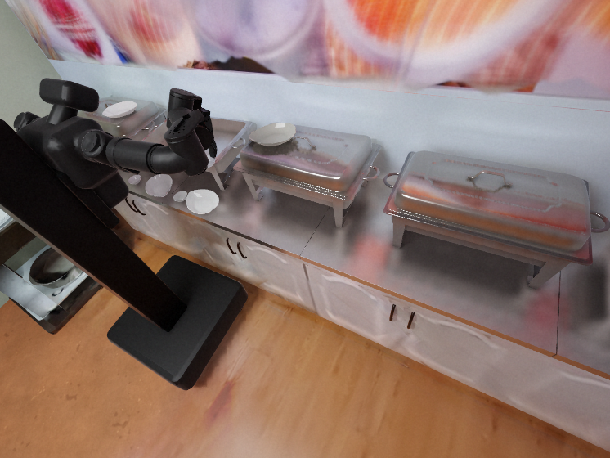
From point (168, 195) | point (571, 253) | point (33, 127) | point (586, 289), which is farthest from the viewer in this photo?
point (168, 195)

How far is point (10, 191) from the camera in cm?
80.2

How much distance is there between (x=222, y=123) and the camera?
1529 millimetres

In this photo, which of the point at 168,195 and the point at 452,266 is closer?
the point at 452,266

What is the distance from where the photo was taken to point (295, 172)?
1108 millimetres

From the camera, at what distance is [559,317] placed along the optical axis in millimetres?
929

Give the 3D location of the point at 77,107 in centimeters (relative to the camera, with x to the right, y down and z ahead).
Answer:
(-71.8, -38.3, 89.3)

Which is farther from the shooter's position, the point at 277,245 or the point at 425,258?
the point at 277,245

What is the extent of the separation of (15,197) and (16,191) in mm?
17

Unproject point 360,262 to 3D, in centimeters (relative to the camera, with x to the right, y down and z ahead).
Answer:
(19.9, 12.0, 112.4)

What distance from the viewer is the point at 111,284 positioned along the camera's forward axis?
118.0 centimetres

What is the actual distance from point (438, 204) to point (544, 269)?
1.125ft

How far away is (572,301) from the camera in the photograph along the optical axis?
95.3cm

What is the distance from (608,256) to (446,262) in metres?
0.485

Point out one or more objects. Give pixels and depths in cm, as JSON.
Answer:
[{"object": "steel chafing dish", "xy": [338, 204], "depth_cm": 111.6}, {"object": "oval dish", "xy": [259, 135], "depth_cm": 124.3}]

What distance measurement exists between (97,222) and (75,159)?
259mm

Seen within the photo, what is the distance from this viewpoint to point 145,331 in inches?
62.76

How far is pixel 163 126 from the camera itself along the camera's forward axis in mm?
1581
